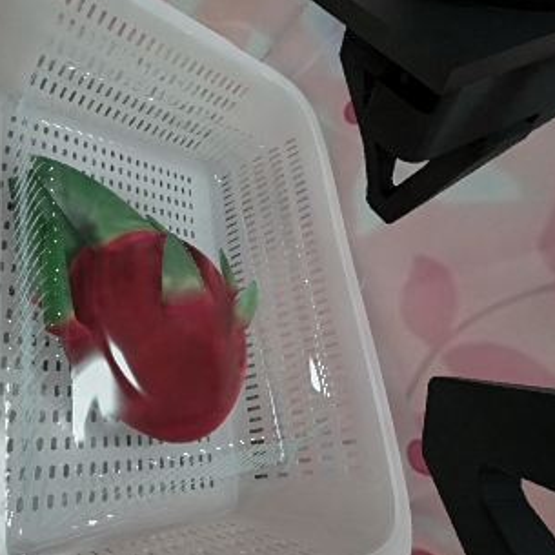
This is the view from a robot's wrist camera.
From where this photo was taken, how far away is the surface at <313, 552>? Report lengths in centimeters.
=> Around 20.3 cm.
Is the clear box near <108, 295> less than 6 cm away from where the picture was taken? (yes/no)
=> no
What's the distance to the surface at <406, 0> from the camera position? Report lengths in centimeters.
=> 10.3 cm.
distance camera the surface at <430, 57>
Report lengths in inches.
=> The depth is 3.6 in.
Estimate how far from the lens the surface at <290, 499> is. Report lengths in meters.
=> I'd estimate 0.260 m.
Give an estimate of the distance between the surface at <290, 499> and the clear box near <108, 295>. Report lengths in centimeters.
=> approx 18.6 cm
